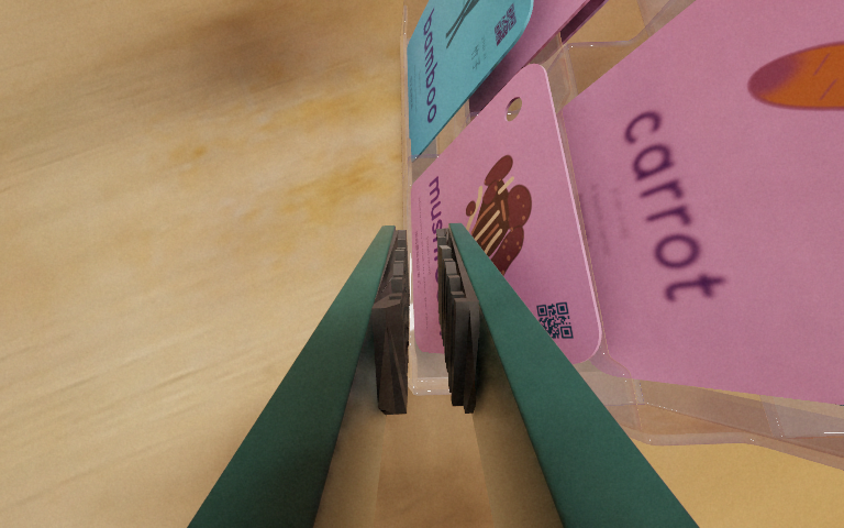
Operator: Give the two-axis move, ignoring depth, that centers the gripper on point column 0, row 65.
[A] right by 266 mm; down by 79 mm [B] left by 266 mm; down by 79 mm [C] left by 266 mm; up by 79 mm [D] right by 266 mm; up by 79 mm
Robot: [C] left by 266 mm; up by 79 mm
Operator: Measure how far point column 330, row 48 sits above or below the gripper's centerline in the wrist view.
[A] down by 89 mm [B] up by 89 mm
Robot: [B] up by 89 mm
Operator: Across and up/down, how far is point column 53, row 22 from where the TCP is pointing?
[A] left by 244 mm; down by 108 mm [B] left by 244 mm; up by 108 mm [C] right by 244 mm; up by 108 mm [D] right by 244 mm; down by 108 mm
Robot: [B] left by 244 mm; up by 108 mm
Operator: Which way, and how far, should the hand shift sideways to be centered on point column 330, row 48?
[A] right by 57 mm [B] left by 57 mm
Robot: [B] left by 57 mm
